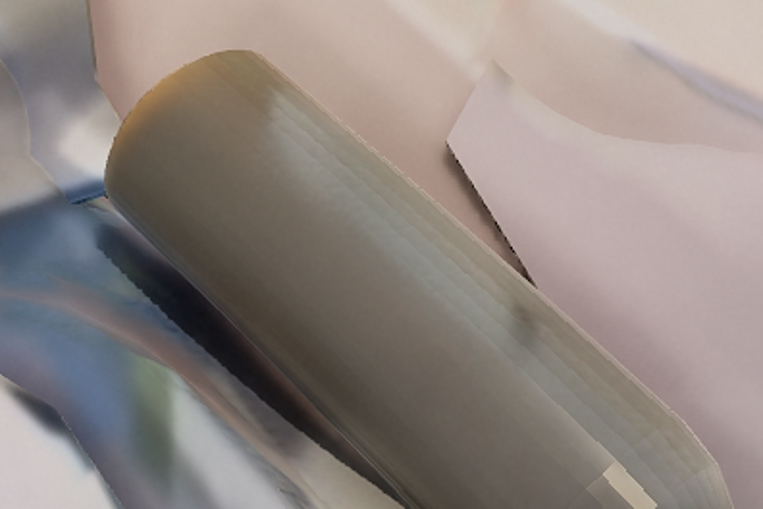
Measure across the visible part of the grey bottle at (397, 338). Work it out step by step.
True size ≈ 5.8 cm
Endpoints: (325, 419), (485, 242)
Apparent size = √((485 - 325)² + (419 - 242)²) = 239 px
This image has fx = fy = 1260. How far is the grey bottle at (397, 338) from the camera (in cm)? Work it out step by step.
Depth = focal length · true size / apparent size = 1260 · 5.8 / 239 = 30.6 cm
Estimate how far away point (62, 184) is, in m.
0.38
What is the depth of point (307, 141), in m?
0.32
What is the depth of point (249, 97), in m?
0.33
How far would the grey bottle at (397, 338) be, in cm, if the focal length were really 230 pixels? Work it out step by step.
Depth = focal length · true size / apparent size = 230 · 5.8 / 239 = 5.6 cm
